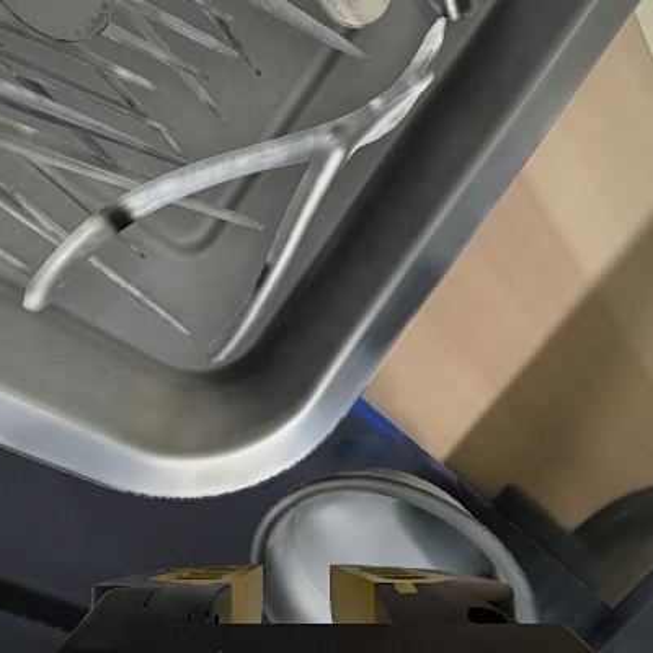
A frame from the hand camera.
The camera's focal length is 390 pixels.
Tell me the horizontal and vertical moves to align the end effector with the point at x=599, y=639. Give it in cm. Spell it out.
right: seventeen centimetres, down: eight centimetres
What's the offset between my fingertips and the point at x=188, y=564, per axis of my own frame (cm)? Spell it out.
left: four centimetres, up: zero centimetres, forward: one centimetre
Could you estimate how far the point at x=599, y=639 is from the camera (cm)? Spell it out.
twenty-one centimetres
